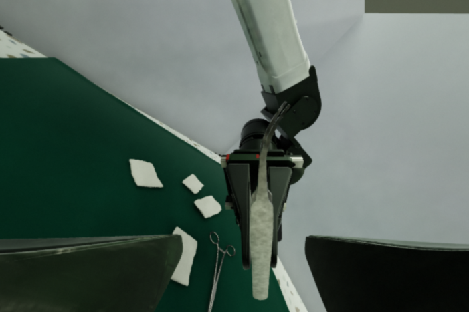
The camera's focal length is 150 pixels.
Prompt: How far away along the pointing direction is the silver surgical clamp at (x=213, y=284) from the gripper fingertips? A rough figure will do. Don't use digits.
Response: Eleven centimetres

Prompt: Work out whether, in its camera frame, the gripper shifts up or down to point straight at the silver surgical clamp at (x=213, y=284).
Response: Down

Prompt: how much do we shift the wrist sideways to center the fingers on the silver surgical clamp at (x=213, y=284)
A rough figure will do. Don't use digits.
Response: Left six centimetres

